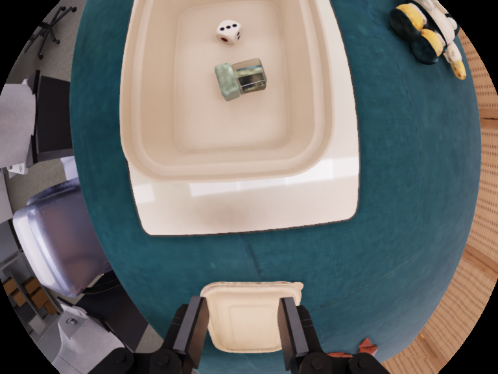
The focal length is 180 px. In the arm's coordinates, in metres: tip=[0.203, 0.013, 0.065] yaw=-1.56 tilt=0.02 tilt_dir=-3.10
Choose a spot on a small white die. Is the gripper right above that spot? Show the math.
Small white die: pixel (227, 28)
Spot straight below the gripper: (245, 237)
Offset right in the image ≈ -0.013 m
Offset up in the image ≈ 0.183 m
Image right, in the arm's axes = (cos(yaw), sin(yaw)) = (cos(-1.56), sin(-1.56)) = (0.011, -1.000)
Image up, in the arm's axes = (-sin(yaw), cos(yaw)) = (1.000, 0.011)
Move = offset right × image right + offset up × image up = -0.013 × (0.011, -1.000) + 0.183 × (1.000, 0.011) = (0.183, 0.015) m
New position = tip + move = (0.203, 0.013) + (0.183, 0.015) = (0.386, 0.028) m
Distance to move = √(0.183² + 0.015²) = 0.184 m
Lined up (within 0.02 m)? 0.184 ≥ 0.02, so no
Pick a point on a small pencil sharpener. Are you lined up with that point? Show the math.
Small pencil sharpener: pixel (231, 90)
Spot straight below the gripper: (245, 237)
Offset right in the image ≈ -0.008 m
Offset up in the image ≈ 0.125 m
Image right, in the arm's axes = (cos(yaw), sin(yaw)) = (cos(-1.56), sin(-1.56)) = (0.011, -1.000)
Image up, in the arm's axes = (-sin(yaw), cos(yaw)) = (1.000, 0.011)
Move = offset right × image right + offset up × image up = -0.008 × (0.011, -1.000) + 0.125 × (1.000, 0.011) = (0.125, 0.009) m
New position = tip + move = (0.203, 0.013) + (0.125, 0.009) = (0.328, 0.022) m
Distance to move = √(0.125² + 0.009²) = 0.125 m
Lined up (within 0.02 m)? 0.125 ≥ 0.02, so no
